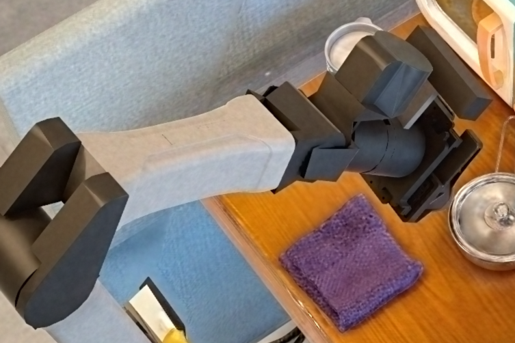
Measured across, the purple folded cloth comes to 0.10 m.
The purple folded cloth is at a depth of 1.72 m.
